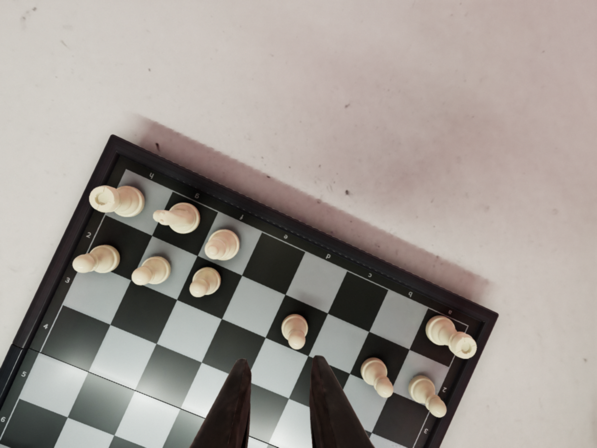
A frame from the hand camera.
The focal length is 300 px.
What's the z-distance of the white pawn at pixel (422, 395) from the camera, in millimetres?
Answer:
The depth is 171 millimetres.
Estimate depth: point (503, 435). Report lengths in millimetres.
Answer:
208 millimetres from the camera.
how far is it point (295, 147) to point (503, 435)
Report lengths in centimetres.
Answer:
Best guess: 24.2 centimetres.
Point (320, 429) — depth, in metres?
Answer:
Looks like 0.064 metres.
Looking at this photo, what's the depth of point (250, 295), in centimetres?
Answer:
That's 17.3 centimetres.
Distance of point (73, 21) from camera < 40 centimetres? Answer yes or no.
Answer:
yes
